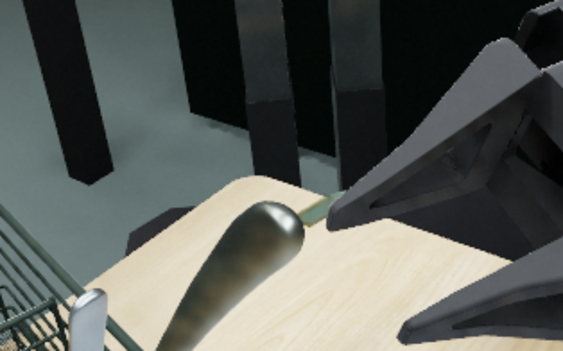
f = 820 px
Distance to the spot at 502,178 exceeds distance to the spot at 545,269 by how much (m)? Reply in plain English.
0.069 meters behind.
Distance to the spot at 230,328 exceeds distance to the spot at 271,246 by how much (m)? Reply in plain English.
0.289 meters behind.
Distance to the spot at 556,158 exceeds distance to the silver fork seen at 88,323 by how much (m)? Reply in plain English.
0.092 meters behind.
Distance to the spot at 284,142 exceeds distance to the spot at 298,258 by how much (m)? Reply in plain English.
0.351 meters behind.
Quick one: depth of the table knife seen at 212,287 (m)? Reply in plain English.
The depth is 0.232 meters.
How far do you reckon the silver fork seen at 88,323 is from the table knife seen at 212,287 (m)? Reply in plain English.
Somewhere around 0.037 meters.
